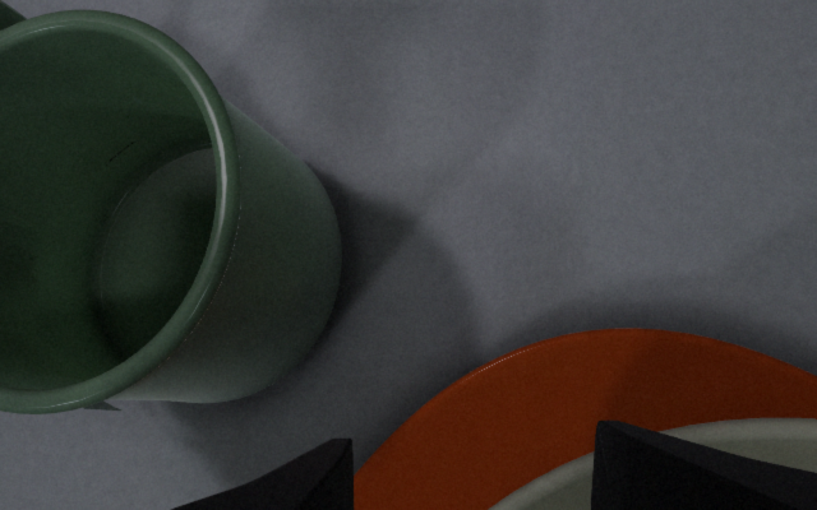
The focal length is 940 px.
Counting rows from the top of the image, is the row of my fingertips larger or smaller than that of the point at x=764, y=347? larger
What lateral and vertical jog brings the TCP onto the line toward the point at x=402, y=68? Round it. left by 1 centimetre, up by 3 centimetres
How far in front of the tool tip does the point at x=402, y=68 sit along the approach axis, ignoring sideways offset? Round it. approximately 17 centimetres
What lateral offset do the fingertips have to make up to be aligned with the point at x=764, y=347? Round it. right by 8 centimetres
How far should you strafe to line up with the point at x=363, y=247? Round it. left by 2 centimetres
